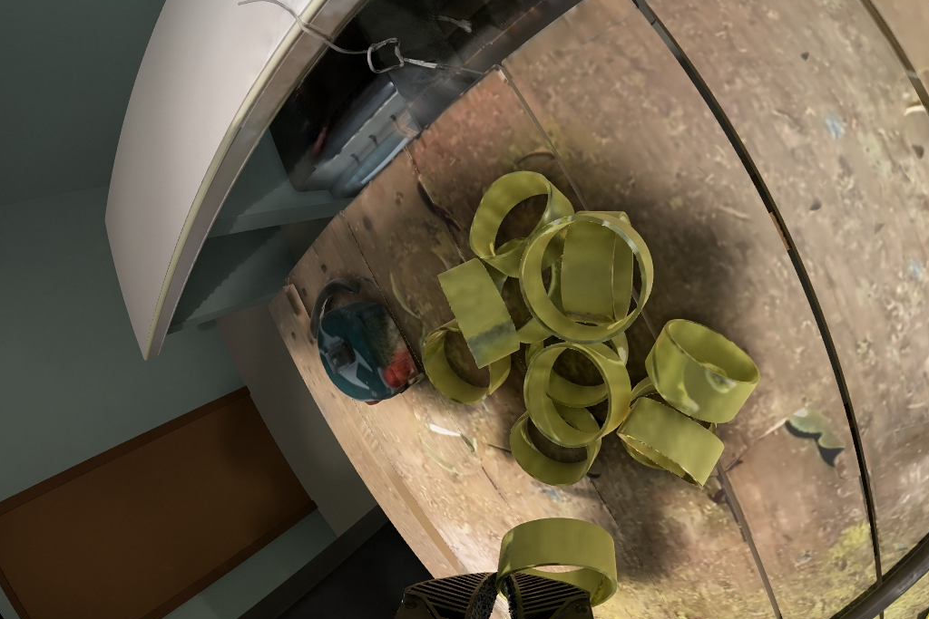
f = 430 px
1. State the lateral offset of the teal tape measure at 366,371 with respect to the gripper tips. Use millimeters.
96 left
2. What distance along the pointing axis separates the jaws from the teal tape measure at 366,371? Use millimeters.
104
